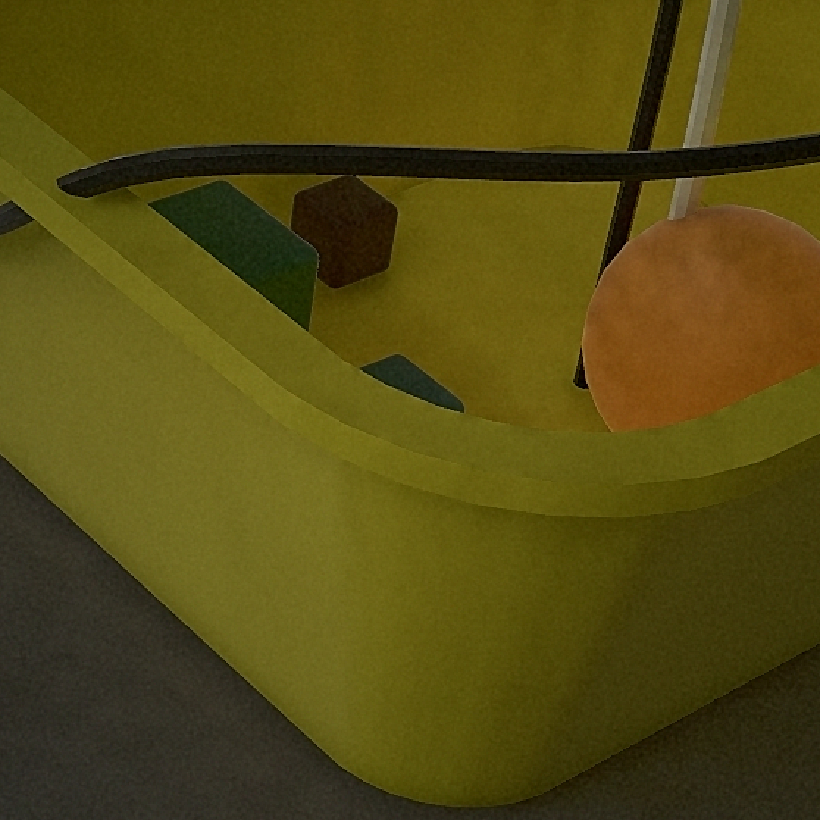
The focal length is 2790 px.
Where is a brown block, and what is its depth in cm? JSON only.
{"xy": [344, 221], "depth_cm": 94.3}
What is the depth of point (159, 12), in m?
0.908
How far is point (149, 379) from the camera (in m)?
0.754
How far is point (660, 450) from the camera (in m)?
0.662
